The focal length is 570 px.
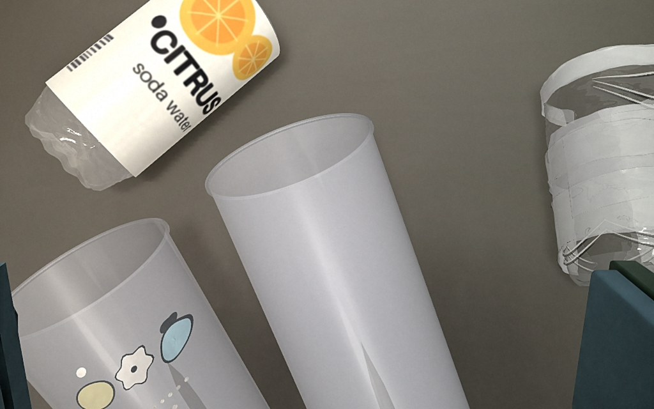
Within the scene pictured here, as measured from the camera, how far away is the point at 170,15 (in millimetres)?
263

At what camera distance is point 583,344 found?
80mm

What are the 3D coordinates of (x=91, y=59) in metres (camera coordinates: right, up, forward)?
(-0.107, 0.066, 0.260)

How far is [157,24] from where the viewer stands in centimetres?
26.2

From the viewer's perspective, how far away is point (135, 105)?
0.258 m

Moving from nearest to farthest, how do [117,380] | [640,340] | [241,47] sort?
[640,340] < [117,380] < [241,47]

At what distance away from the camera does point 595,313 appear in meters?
0.076

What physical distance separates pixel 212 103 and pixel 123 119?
45mm

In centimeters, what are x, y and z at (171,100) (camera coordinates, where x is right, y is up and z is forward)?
(-7.3, 4.8, 26.6)

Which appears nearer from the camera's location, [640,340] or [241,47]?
[640,340]

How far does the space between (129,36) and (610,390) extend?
0.817 feet

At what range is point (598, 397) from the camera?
0.247 ft

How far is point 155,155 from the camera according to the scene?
0.281 meters

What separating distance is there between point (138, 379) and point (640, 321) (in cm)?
18.1

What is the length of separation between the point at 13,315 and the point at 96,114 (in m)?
0.192

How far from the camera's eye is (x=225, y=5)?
26.7 centimetres

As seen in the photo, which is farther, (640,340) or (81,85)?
(81,85)
